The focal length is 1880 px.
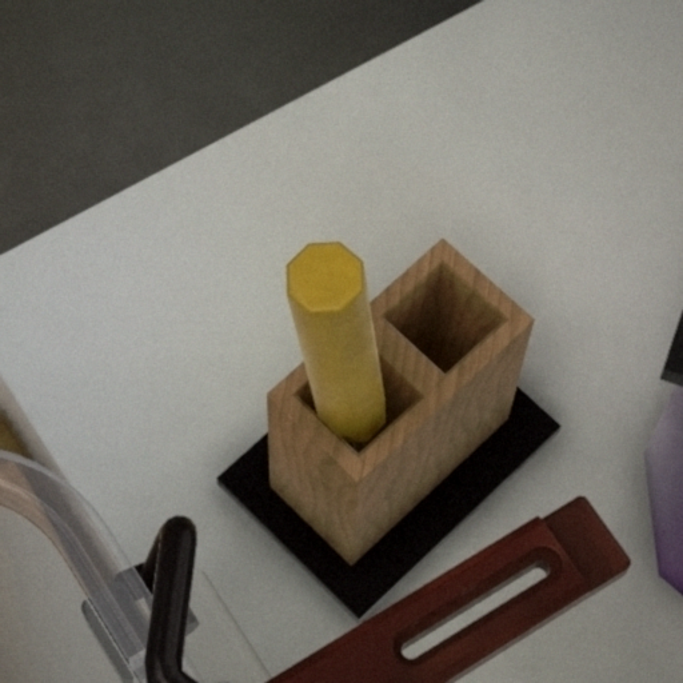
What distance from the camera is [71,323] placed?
0.543m

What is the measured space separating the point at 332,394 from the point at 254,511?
0.308ft

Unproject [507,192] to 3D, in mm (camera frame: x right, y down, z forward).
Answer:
(50, -45, 564)

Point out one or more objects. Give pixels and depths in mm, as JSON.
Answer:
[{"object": "caddy", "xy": [458, 390], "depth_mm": 460}, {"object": "yellow-handled hook", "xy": [338, 372], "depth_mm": 418}]

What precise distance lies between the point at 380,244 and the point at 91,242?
8.5 cm

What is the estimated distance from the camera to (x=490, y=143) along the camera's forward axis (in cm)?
57.1

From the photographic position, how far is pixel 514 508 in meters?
0.522

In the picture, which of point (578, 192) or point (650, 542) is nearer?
point (650, 542)

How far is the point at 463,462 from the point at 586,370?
48 mm

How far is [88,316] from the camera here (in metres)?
0.544

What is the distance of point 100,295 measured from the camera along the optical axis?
54.7 centimetres

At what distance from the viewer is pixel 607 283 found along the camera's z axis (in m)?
0.552

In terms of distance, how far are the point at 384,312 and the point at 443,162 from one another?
11.1cm

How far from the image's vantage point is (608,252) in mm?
556

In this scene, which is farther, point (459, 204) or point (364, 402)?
point (459, 204)

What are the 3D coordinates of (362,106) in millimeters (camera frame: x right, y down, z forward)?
(6, -72, 575)

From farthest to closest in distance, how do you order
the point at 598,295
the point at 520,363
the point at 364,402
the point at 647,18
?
the point at 647,18, the point at 598,295, the point at 520,363, the point at 364,402

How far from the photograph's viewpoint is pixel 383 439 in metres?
0.455
